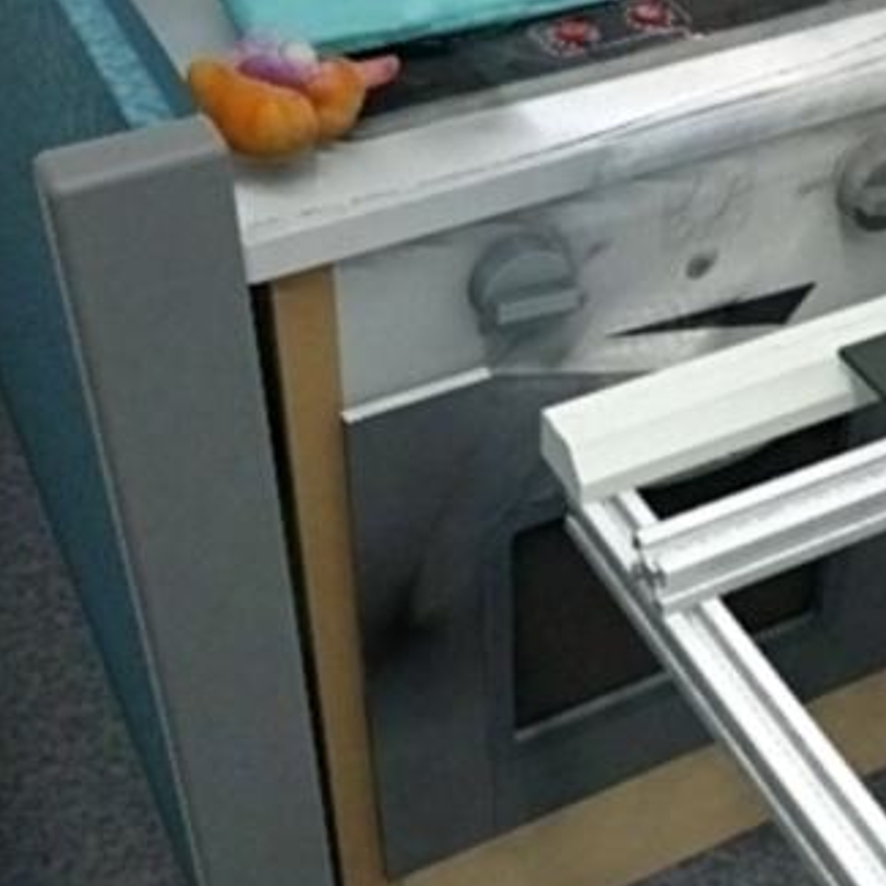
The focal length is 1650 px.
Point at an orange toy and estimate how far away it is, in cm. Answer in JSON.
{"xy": [284, 110], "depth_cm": 58.6}
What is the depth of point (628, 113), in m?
0.662
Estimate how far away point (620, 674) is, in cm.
86.9
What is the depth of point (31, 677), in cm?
124.2
